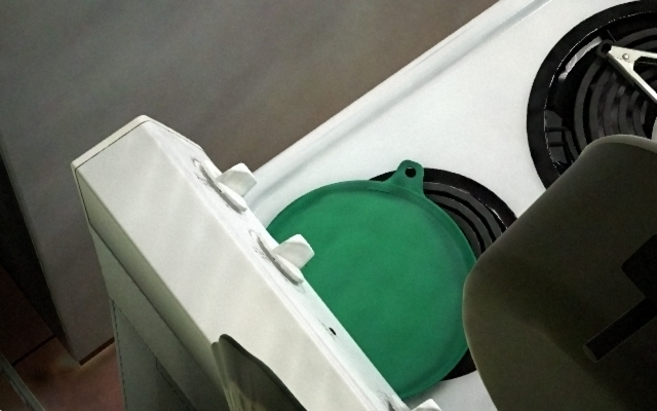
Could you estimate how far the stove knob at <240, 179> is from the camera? roughly 1.56 metres
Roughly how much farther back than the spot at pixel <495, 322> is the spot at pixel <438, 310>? roughly 0.89 metres
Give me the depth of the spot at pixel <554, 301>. roughly 0.76 metres
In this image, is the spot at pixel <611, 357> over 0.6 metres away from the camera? yes
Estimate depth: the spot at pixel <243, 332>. roughly 1.46 metres
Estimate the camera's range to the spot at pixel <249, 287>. roughly 1.47 metres
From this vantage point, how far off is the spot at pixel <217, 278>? roughly 1.47 metres
